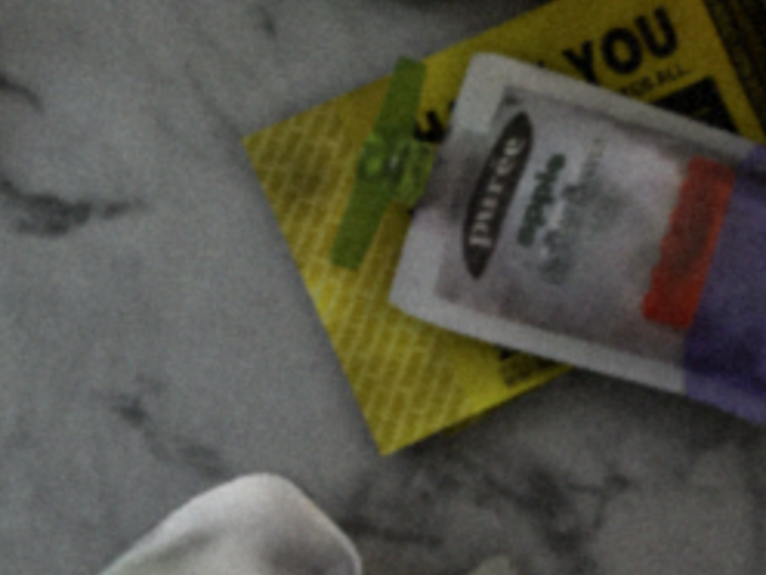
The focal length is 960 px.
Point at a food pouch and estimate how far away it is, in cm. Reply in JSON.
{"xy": [529, 245], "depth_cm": 26.4}
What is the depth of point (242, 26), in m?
0.294
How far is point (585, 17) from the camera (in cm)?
29.0
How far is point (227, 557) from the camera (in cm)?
16.7
